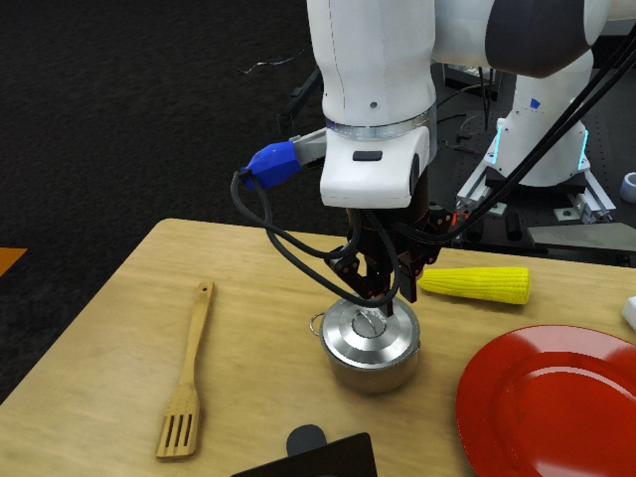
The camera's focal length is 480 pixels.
Q1. depth check: the spot at pixel column 155, row 241 vs the metal pot at pixel column 343, row 370, which is farther
(1) the metal pot at pixel column 343, row 370
(2) the spot at pixel column 155, row 241
A1. (2) the spot at pixel column 155, row 241

Q2. The corn toy at pixel column 443, row 282: more than 50cm from the lens or not?
(1) No
(2) Yes
A2. (2) Yes

Q3. The wooden slotted spatula at pixel column 187, row 400 from the metal pot at pixel column 343, row 370, distance?
(1) 11.4cm
(2) 19.8cm
A3. (2) 19.8cm

Q4. Quick sanity check: the wooden slotted spatula at pixel column 187, row 400 more than 30cm out from the camera?
(1) No
(2) Yes
A4. (2) Yes

